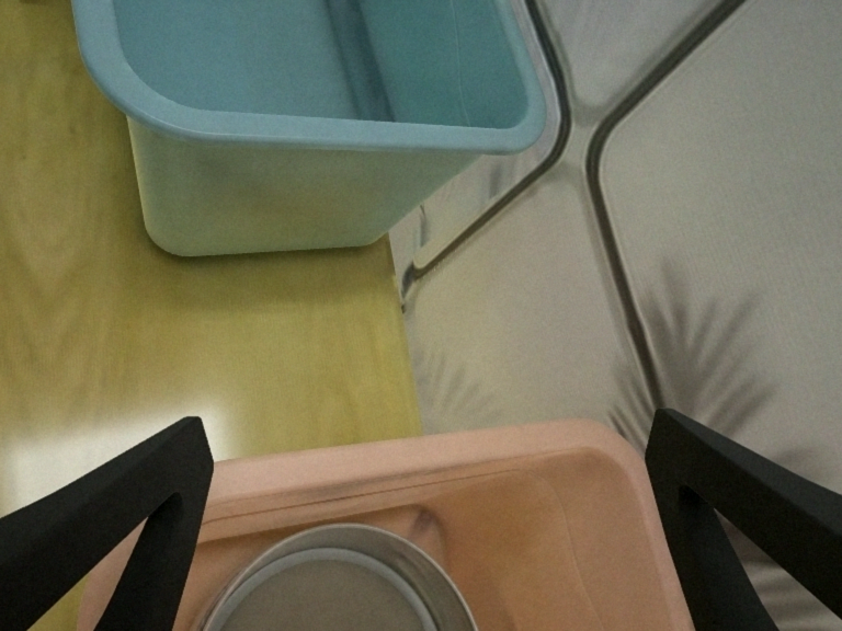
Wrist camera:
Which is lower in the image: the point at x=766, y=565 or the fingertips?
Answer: The point at x=766, y=565 is lower in the image.
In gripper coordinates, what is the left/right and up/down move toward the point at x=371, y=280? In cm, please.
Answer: Move the gripper 4.0 cm to the left and 11.8 cm down.
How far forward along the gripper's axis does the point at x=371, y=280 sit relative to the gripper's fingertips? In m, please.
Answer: Estimated 0.303 m.
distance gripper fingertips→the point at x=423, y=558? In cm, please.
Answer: Distance is 22.6 cm.
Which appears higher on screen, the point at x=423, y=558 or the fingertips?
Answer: In the 2D image, the fingertips appear higher than the point at x=423, y=558.
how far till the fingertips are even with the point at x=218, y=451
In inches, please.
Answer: 6.7 in more.
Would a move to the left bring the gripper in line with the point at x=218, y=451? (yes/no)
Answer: yes
